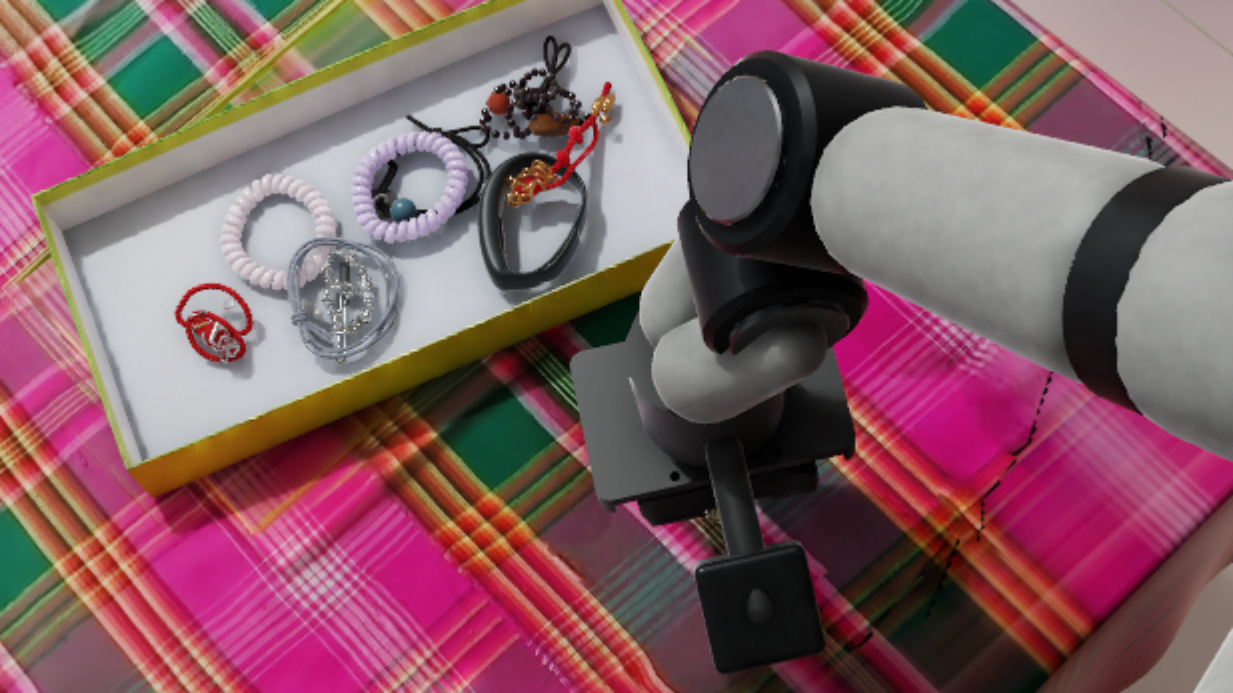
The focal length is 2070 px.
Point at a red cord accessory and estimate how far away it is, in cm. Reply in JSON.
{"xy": [192, 326], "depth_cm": 93.7}
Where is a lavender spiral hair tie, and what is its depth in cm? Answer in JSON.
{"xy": [450, 148], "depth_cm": 95.6}
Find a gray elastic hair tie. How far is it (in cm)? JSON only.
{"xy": [302, 318], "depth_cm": 92.9}
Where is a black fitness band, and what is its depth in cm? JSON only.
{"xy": [490, 208], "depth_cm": 93.7}
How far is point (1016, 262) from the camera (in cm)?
53.9
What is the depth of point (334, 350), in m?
0.929
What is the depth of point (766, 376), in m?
0.699
